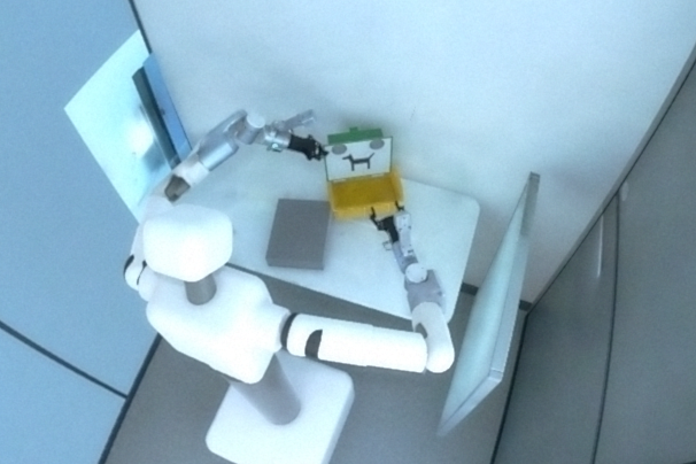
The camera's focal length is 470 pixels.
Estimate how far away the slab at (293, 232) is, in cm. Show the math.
Real size ≈ 20.0 cm
Edges: (271, 229), (328, 238)
Apparent size = √((328 - 271)² + (238 - 229)²) = 58 px
Depth = focal length · real size / apparent size = 470 · 20.0 / 58 = 162.1 cm
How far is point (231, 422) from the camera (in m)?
1.749
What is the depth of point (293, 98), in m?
1.554
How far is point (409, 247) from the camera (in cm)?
128.3
